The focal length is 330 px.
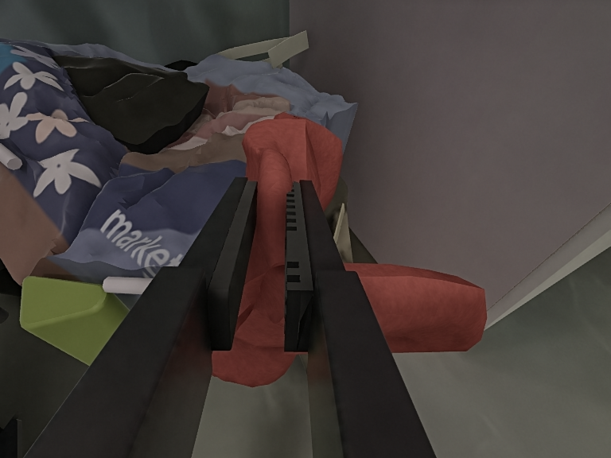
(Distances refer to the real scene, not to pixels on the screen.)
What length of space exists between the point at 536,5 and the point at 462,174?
0.542 feet

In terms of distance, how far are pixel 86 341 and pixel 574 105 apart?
1.369 ft

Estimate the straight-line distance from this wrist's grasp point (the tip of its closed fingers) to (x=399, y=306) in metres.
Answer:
0.056

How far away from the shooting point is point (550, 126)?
0.277 metres

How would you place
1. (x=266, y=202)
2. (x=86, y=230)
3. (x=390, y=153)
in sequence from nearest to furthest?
(x=266, y=202) → (x=86, y=230) → (x=390, y=153)

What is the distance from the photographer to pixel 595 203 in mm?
269

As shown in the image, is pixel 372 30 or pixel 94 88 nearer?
pixel 94 88

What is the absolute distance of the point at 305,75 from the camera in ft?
1.998

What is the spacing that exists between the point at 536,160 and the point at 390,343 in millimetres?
255

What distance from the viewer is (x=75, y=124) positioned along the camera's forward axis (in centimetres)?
31.5

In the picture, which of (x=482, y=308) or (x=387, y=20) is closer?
(x=482, y=308)

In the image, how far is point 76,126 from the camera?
315mm

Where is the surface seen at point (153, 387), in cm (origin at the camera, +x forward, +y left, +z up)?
(2.8, 1.3, -1.3)

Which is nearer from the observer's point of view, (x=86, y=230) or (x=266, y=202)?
(x=266, y=202)

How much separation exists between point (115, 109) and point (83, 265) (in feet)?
0.670

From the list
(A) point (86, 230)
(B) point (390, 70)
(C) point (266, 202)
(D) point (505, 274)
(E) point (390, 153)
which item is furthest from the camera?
(E) point (390, 153)

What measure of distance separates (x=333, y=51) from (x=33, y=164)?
16.39 inches

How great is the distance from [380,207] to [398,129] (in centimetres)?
14.9

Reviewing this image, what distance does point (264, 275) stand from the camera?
9.3 centimetres

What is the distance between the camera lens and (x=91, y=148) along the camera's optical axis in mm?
306

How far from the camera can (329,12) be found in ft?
1.570

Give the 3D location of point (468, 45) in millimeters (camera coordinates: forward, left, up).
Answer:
(313, -155, 174)

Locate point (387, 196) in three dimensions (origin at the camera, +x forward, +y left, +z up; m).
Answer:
(0.525, -0.130, 0.052)

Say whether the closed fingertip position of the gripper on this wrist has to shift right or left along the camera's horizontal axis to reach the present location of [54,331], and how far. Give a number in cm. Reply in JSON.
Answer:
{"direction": "left", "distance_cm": 16.6}

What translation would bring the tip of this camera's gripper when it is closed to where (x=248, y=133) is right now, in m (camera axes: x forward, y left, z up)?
(0.013, 0.010, 0.023)

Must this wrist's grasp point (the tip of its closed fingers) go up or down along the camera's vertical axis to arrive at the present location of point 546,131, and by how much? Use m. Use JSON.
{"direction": "up", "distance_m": 0.074}

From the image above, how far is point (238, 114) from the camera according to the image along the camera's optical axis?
39.2 centimetres
